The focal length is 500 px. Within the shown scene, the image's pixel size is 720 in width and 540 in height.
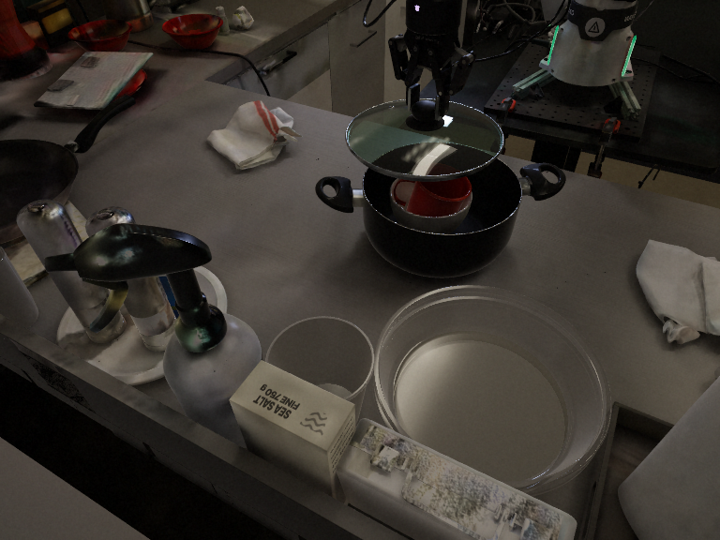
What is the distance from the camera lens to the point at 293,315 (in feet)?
2.39

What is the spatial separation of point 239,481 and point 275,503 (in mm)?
42

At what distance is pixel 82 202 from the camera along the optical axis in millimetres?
927

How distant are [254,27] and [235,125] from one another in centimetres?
63.8

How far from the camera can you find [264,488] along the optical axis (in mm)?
466

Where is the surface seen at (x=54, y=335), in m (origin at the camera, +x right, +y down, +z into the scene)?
(-0.430, 0.092, 0.707)

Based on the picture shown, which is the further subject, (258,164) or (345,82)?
(345,82)

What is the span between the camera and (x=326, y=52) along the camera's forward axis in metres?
1.81

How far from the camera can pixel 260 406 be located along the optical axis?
432 mm

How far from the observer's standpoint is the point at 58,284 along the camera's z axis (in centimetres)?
61.1

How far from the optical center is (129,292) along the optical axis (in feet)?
1.96

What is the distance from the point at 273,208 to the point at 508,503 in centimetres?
64.3

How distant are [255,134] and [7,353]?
0.60 metres

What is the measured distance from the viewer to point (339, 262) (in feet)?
2.64

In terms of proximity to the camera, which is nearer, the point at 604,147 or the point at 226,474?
the point at 226,474

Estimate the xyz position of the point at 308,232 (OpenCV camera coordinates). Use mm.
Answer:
(-87, -65, 858)
